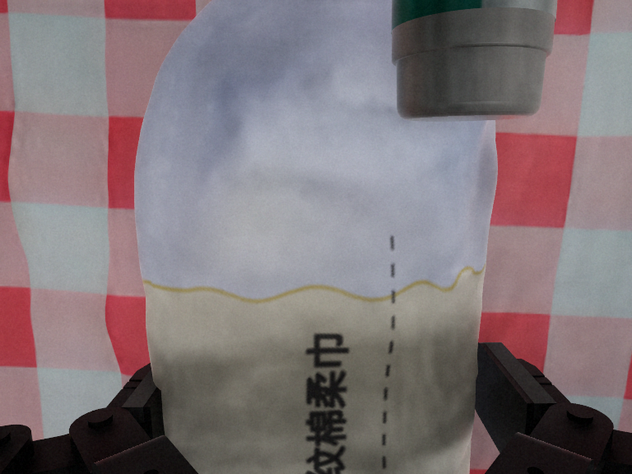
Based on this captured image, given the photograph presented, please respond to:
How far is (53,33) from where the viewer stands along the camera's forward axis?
20.1cm

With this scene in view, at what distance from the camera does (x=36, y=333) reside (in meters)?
0.227

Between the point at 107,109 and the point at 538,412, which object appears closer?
the point at 538,412

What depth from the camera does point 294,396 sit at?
0.109 m

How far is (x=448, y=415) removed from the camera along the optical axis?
117 mm

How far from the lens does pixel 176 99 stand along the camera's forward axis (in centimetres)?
10.0

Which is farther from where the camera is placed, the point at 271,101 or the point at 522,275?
the point at 522,275

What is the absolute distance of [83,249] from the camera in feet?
0.715

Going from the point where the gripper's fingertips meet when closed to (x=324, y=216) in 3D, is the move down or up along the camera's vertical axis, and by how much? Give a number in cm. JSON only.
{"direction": "up", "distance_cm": 4.5}

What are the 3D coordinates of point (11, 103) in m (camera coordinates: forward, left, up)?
(0.207, 0.134, 0.059)

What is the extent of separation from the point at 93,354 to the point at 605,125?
256 millimetres

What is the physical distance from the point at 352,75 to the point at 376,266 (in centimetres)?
4.1

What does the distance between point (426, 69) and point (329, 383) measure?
8.1cm

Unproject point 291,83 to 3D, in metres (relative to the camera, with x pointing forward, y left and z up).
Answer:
(0.099, 0.005, 0.032)

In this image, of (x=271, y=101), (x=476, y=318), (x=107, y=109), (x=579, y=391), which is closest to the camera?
(x=271, y=101)

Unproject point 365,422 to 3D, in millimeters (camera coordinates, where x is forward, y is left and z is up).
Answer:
(111, -12, -44)

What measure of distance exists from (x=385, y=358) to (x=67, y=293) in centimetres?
17.6

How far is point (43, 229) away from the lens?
216 mm

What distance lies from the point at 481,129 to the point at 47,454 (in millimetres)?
118

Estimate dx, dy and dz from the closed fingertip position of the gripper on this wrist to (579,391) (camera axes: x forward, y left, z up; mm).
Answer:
(77, -122, -34)

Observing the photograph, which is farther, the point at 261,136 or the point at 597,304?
the point at 597,304

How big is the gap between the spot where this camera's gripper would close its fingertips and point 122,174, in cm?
13.0

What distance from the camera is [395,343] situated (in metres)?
0.106

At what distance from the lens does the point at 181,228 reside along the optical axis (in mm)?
101

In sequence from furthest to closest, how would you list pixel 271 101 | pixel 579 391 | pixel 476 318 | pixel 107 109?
pixel 579 391 > pixel 107 109 > pixel 476 318 > pixel 271 101

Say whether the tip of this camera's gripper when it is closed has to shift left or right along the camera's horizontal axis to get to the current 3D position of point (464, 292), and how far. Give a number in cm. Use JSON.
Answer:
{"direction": "right", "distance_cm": 3.1}

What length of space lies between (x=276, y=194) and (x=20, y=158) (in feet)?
0.547
